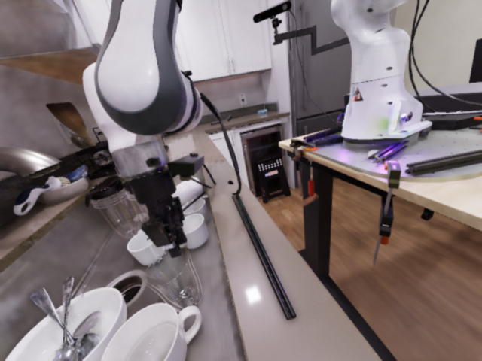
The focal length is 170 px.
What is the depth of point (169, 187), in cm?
32.7
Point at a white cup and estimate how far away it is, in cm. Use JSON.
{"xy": [154, 335], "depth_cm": 30.3}
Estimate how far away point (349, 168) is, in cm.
44.6
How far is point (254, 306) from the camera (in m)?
0.173
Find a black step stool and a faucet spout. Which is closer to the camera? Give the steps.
Black step stool: pixel (268, 171), depth ≈ 190.8 cm
Faucet spout: pixel (38, 165), depth ≈ 26.7 cm
Comparison: 26.7 < 190.8
Answer: faucet spout
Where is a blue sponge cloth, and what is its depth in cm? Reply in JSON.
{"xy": [83, 171], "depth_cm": 58.3}
